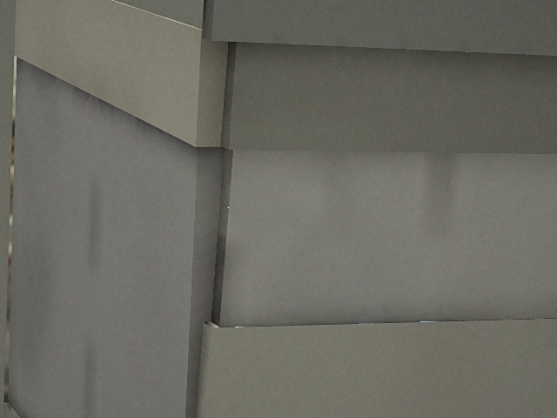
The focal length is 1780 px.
**Question:** Looking at this photo, what's the depth of the surface at (458, 144)?
(1) 10.28 meters
(2) 6.22 meters
(3) 2.28 meters
(4) 3.76 meters
**Answer:** 4

**Question:** Find the distance between the surface at (142, 158) and the camera.
(1) 2.45 meters
(2) 3.89 meters
**Answer:** 2

**Question:** closer one? the surface at (155, 415) / the surface at (25, 3)
(1) the surface at (25, 3)
(2) the surface at (155, 415)
**Answer:** 2

**Question:** From the camera's point of view, which is nearer: the surface at (371, 126) or the surface at (73, 1)?
(1) the surface at (371, 126)
(2) the surface at (73, 1)
**Answer:** 1

**Question:** Distance of the surface at (135, 318) from the lens?
(1) 1.22 meters
(2) 1.81 meters
(3) 3.97 meters
(4) 2.68 meters
**Answer:** 3

